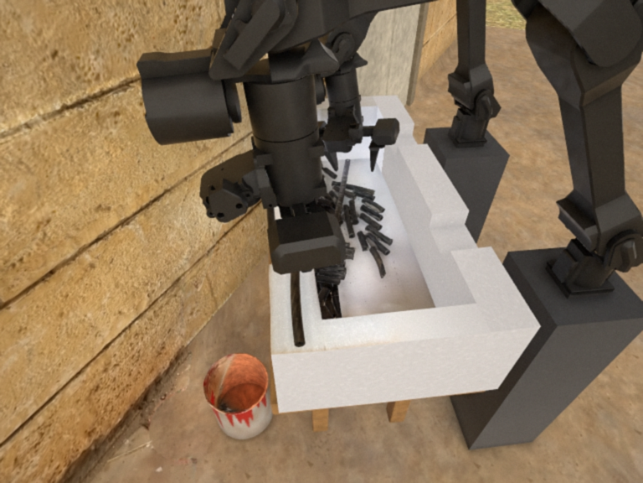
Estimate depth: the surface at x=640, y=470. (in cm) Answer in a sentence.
The depth is 77.5 centimetres.
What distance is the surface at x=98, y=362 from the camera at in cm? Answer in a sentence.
I'd say 71.3 centimetres.
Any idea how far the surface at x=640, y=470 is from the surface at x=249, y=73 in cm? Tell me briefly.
About 103.5 centimetres, straight-line.
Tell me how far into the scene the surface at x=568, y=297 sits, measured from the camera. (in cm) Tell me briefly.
Depth: 53.1 centimetres.
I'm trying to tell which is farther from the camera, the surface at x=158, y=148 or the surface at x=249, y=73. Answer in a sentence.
The surface at x=158, y=148 is further.
